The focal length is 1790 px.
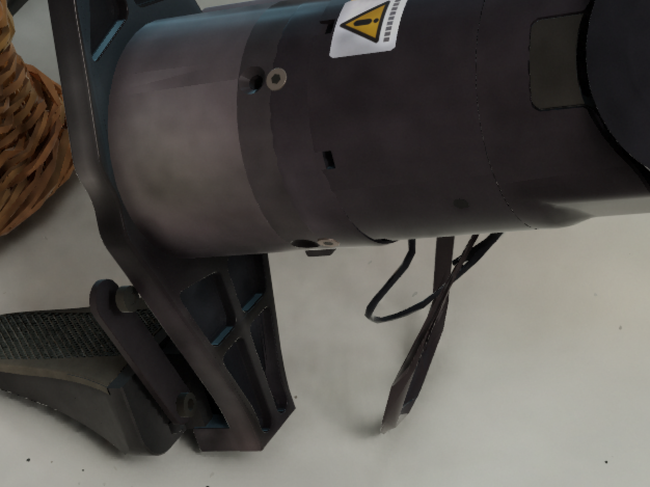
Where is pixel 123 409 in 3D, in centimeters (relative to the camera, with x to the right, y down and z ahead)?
(-5.0, 4.1, 43.9)

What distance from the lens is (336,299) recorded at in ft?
1.74

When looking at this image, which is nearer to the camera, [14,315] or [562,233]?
[14,315]

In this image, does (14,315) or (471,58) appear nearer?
(471,58)

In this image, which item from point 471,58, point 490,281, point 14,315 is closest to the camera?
point 471,58

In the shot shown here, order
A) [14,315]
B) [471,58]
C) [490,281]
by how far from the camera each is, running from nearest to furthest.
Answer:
[471,58] < [14,315] < [490,281]

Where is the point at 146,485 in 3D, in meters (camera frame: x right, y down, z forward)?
(-0.045, 0.062, 0.452)

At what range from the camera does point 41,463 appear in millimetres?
455

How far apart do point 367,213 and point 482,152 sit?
3.4 cm

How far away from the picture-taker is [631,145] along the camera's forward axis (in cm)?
33.7

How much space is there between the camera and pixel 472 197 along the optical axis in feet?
1.21

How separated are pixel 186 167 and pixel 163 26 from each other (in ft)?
0.12

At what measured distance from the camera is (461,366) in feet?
1.67

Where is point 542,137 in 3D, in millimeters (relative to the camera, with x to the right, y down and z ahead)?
(42, -21, 353)

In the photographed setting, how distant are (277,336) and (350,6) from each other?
4.33 inches

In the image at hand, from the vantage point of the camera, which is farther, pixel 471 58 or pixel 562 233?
pixel 562 233

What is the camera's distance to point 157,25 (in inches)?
16.30

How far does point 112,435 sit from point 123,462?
12mm

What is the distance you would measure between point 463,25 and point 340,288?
18.5cm

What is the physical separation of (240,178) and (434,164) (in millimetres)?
46

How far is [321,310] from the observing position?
1.723ft

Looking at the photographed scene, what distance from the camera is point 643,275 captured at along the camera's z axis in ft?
1.83

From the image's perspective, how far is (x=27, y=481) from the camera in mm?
449
